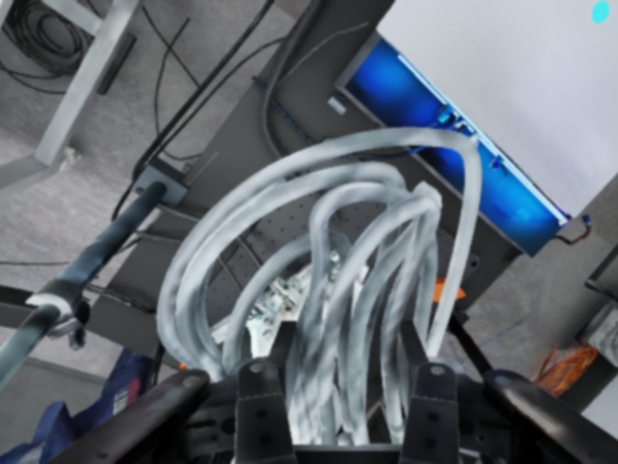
Estimate how far from the lens the coiled grey cable at (219, 227) is. [inches]
5.4
Tell me the distance from the viewpoint to the surface at (368, 388). [inches]
32.1
How far from the camera would you say the surface at (395, 94) is? [inches]
19.7
Is the surface at (507, 227) nearer the camera than the surface at (496, 383) is?
No
Is the distance from the camera to the surface at (104, 441) smaller than the distance from the camera to the surface at (282, 275)?
Yes
